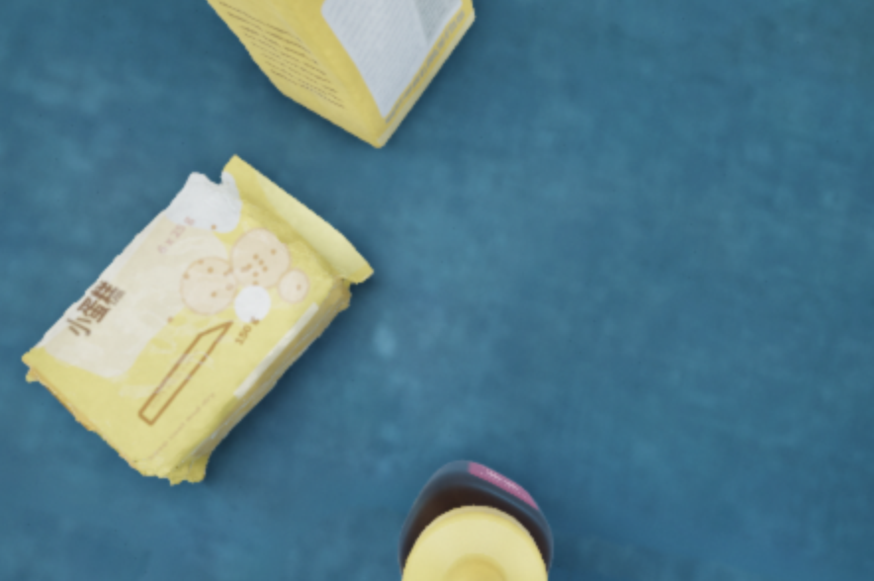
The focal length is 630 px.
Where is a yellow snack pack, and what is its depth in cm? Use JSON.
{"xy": [151, 311], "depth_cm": 28.5}
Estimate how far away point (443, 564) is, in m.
0.175
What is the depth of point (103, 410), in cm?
27.9
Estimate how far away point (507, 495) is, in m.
0.229
